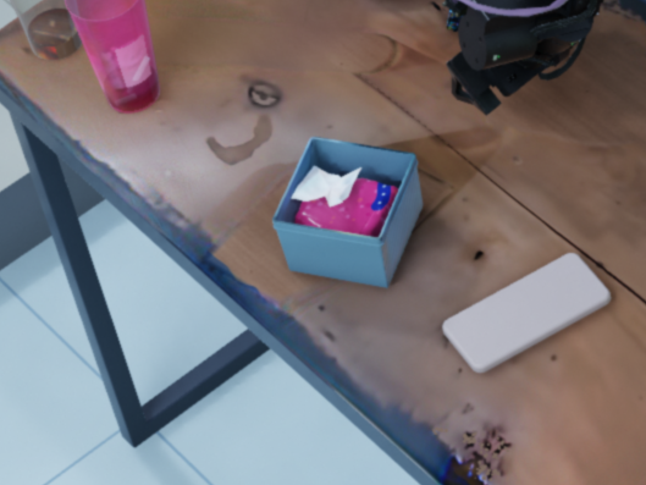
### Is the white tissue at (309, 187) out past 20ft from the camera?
no

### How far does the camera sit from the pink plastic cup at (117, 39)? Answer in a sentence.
From the lens, the pink plastic cup at (117, 39) is about 10.2ft away.

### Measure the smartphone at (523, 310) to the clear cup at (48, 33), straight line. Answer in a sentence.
The Euclidean distance from the smartphone at (523, 310) to the clear cup at (48, 33) measures 2.2ft.

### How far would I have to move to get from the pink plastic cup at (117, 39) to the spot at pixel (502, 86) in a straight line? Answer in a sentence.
The direct distance between the pink plastic cup at (117, 39) and the spot at pixel (502, 86) works out to 1.4ft.

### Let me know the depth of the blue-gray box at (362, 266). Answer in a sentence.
The estimated depth of the blue-gray box at (362, 266) from the camera is 9.8ft.

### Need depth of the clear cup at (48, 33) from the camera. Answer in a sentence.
In this image, the depth of the clear cup at (48, 33) is roughly 10.6ft.

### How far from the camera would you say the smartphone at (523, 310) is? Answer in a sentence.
The range from the camera to the smartphone at (523, 310) is 9.6ft.

